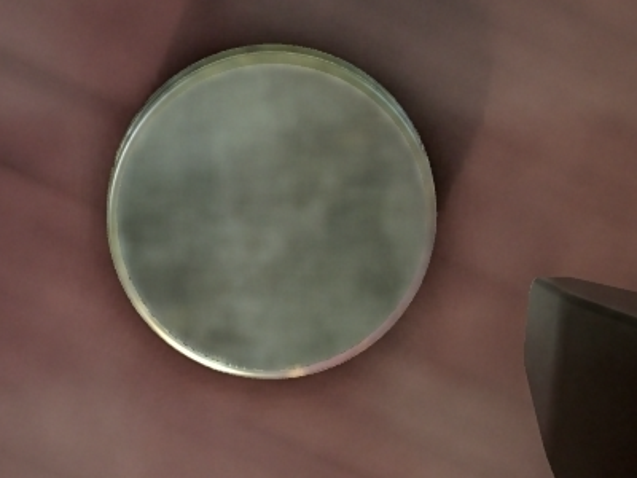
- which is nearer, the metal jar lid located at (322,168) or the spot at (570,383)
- the spot at (570,383)
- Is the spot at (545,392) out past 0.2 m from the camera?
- no
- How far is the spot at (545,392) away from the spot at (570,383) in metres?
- 0.009 m
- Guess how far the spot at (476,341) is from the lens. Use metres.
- 0.184 m
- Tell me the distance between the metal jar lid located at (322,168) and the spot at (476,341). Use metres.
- 0.035 m
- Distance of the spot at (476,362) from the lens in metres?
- 0.184 m
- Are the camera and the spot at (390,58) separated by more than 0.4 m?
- no
